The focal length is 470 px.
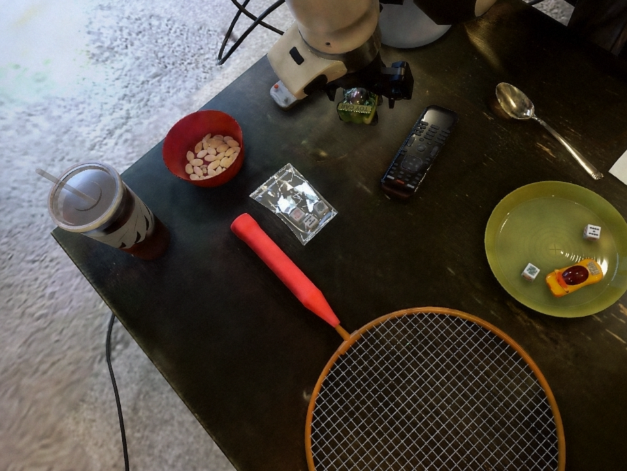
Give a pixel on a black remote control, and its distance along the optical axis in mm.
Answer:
(439, 124), 669 mm

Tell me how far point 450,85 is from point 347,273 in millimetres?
339

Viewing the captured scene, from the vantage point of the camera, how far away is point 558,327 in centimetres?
56.0

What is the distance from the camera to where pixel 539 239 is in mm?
597

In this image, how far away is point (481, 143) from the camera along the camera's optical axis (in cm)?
66.8

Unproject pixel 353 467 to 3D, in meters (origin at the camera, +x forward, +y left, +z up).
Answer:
(0.546, -0.048, -0.271)

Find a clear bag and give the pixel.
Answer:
(294, 191)

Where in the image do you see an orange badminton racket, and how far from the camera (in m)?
(302, 291), 0.608 m

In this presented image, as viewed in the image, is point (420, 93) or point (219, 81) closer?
point (420, 93)

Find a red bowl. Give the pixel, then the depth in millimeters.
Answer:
(225, 125), 725 millimeters

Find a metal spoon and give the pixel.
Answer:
(508, 93)

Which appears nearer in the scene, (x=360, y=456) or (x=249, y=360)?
(x=360, y=456)

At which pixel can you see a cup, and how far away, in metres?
(94, 186), 0.562 metres

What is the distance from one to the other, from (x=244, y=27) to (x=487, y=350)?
114.0cm

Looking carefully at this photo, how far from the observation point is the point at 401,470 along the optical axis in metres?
0.536

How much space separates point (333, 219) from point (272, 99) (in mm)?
224

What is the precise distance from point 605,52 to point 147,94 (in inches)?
43.24

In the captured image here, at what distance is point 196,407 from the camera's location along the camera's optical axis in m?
0.603

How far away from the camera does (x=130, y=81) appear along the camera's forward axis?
134.1 centimetres

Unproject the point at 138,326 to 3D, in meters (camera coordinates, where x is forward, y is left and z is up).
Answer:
(0.655, 0.235, -0.122)

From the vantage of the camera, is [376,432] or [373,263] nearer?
[376,432]

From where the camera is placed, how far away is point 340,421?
0.567 meters

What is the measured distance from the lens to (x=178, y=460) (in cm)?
96.4
